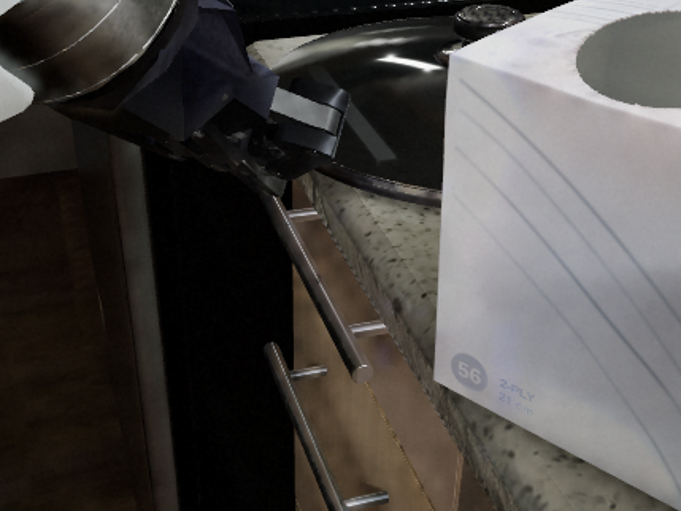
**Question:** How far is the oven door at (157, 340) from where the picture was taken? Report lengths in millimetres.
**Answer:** Looks like 785 mm.

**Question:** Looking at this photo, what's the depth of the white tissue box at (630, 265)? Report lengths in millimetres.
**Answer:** Its depth is about 288 mm.

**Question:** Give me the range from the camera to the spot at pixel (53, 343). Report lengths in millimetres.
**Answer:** Roughly 1808 mm.

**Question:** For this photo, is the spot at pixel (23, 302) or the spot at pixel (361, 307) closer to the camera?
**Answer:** It looks like the spot at pixel (361, 307) is nearer.

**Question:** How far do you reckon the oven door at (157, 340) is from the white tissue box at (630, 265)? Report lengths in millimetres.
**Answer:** Around 551 mm, point to point.

